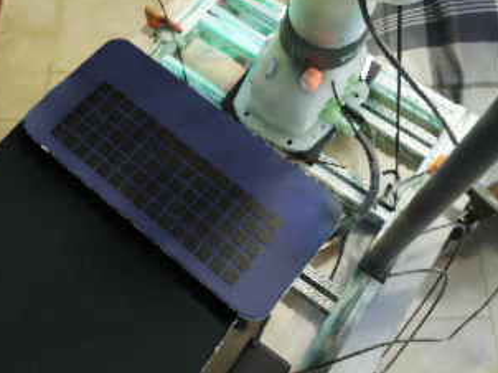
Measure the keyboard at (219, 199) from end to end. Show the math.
True size ≈ 37.1 cm
Edge pixels: (70, 74), (304, 270)
Size in pixels = √((304 − 70)² + (270 − 74)²) = 305 px
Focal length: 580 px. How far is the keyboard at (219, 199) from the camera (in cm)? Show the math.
Depth = focal length × true size ÷ size in pixels = 580 × 37.1 ÷ 305 = 70.6 cm
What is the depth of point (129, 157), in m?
0.680
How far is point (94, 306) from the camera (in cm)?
63.1
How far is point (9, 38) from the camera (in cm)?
184.0
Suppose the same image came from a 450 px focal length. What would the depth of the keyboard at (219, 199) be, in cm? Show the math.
Depth = focal length × true size ÷ size in pixels = 450 × 37.1 ÷ 305 = 54.7 cm
